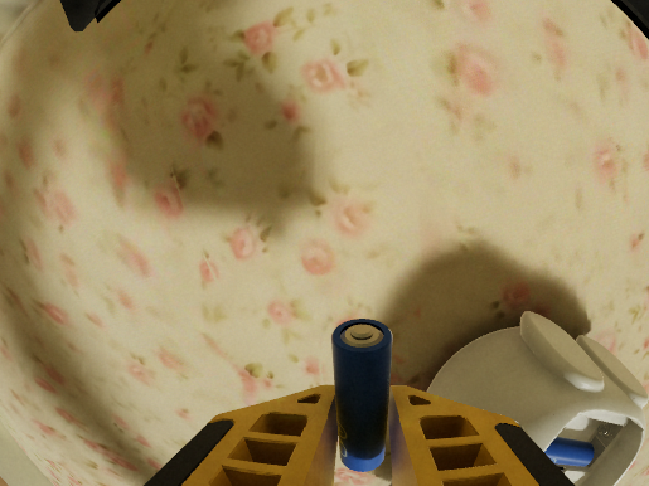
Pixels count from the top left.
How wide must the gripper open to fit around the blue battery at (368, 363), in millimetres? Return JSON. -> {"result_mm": 13}
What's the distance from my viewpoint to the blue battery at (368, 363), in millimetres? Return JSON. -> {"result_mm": 70}
